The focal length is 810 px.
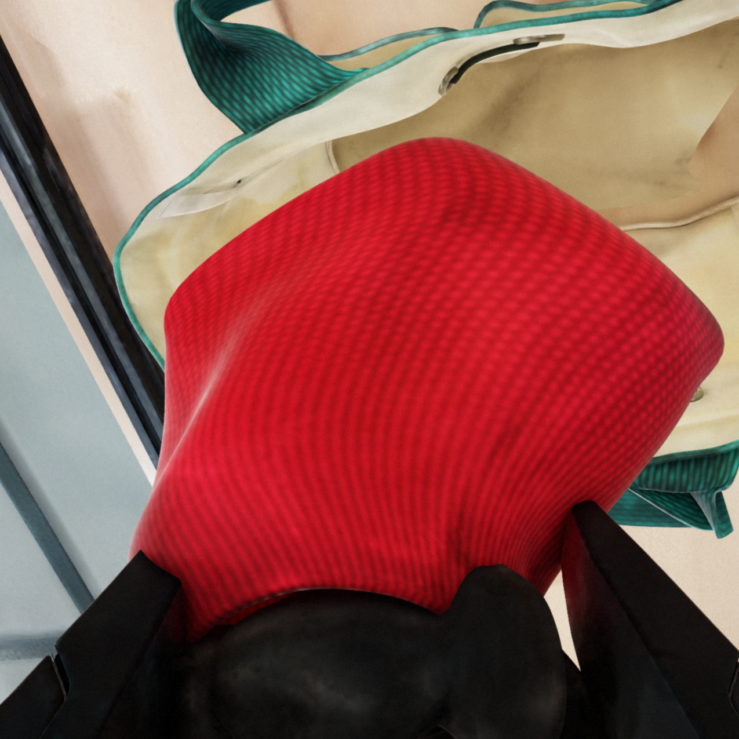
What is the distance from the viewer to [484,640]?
0.095 metres

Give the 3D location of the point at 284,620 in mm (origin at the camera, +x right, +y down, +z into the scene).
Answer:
(-10, 31, 99)

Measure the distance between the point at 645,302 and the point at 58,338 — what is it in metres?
1.595

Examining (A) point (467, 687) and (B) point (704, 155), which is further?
(B) point (704, 155)

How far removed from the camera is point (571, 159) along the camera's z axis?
323 mm

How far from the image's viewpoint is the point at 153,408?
41.6cm

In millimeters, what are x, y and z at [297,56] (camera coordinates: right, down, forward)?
(-17, -72, 186)

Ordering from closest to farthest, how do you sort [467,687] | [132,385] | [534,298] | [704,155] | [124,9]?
[467,687] < [534,298] < [704,155] < [124,9] < [132,385]

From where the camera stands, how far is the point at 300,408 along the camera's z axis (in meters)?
0.105

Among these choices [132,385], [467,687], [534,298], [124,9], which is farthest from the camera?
[132,385]

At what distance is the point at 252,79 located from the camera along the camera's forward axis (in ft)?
0.632

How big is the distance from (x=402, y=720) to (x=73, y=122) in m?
0.351

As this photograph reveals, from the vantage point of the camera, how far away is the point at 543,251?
12.2 cm

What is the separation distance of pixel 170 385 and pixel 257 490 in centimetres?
3.9

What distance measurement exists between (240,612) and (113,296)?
0.300 meters

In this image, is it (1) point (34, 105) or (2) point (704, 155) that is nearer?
(2) point (704, 155)

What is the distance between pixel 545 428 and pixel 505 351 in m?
0.012

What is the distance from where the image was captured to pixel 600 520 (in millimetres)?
117

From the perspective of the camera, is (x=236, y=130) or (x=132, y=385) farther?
(x=132, y=385)

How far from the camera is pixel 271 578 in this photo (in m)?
0.099

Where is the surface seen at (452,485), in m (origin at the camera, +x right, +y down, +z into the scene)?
(0.011, 0.015, 0.104)

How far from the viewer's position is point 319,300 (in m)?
0.118
